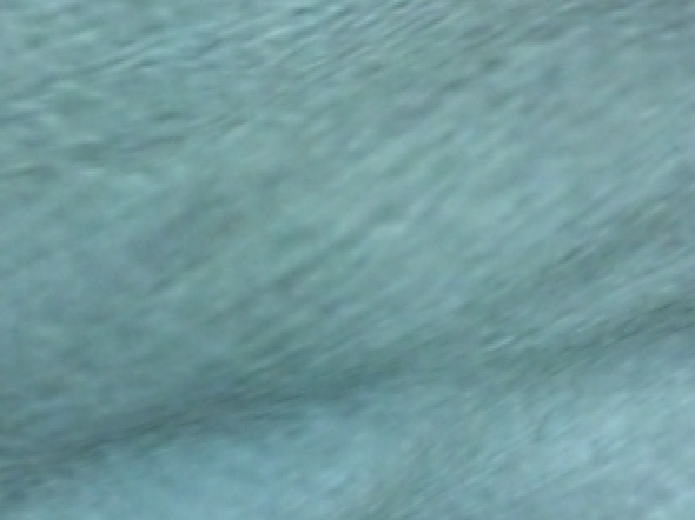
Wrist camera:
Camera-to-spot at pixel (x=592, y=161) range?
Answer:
9.0 centimetres or so.
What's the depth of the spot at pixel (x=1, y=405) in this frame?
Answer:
Somewhere near 9.0 centimetres.
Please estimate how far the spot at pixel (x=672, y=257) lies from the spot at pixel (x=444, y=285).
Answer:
Best guess: 1.3 centimetres.
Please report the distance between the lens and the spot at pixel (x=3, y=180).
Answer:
Roughly 8.1 centimetres.
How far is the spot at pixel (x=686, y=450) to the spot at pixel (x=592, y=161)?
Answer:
I'd say 2.4 centimetres.
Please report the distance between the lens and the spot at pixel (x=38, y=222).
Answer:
The depth is 8.2 centimetres.
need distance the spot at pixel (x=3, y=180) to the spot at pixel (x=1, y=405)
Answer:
About 1.4 centimetres.
